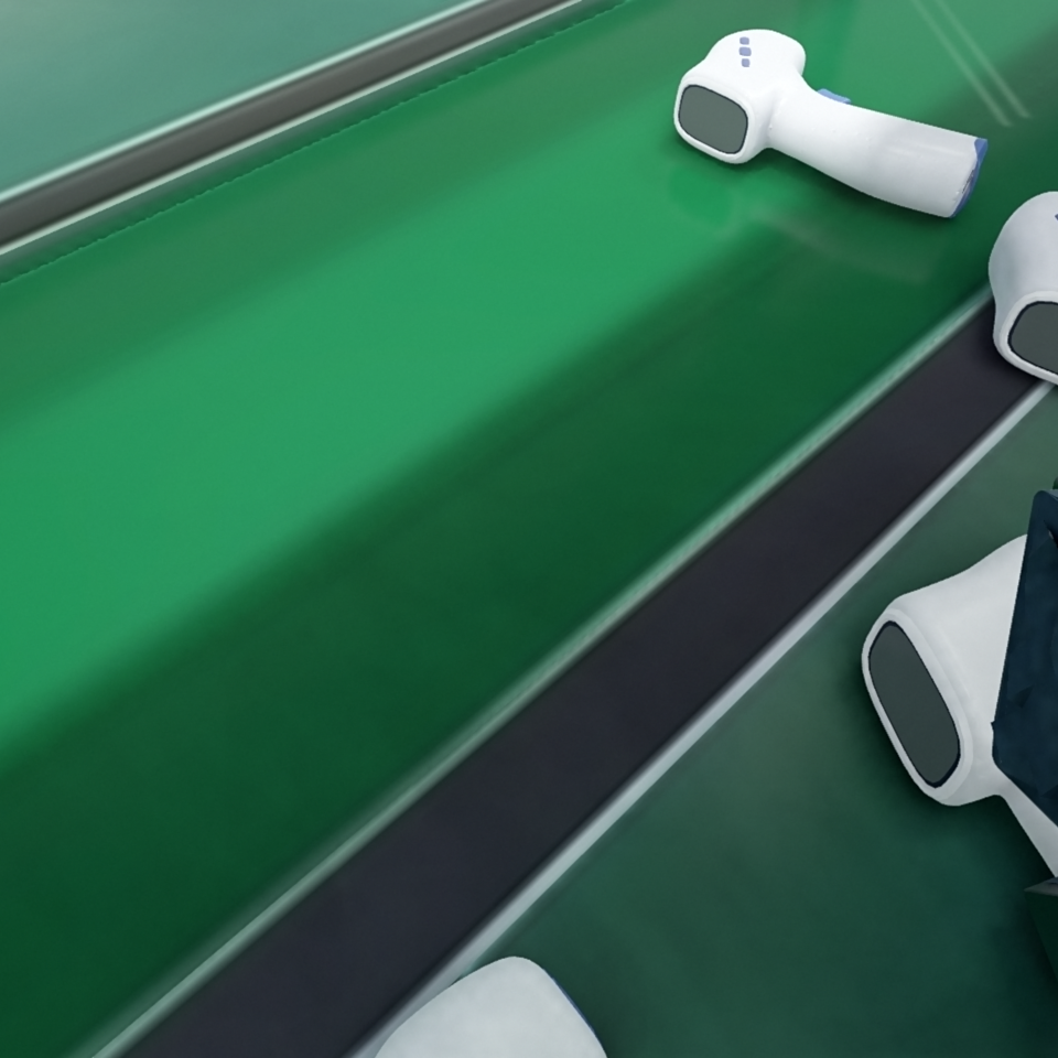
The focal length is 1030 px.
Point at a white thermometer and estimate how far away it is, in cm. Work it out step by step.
Pixel: (777, 107)
Opposite edges: (693, 68), (965, 204)
Size in pixels = √((965 − 693)² + (204 − 68)²) = 304 px
Real size ≈ 13.9 cm
Depth = focal length × real size ÷ size in pixels = 1030 × 13.9 ÷ 304 = 47.1 cm
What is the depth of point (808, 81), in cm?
56.2
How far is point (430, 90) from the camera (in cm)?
56.3
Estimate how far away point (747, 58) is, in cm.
49.6
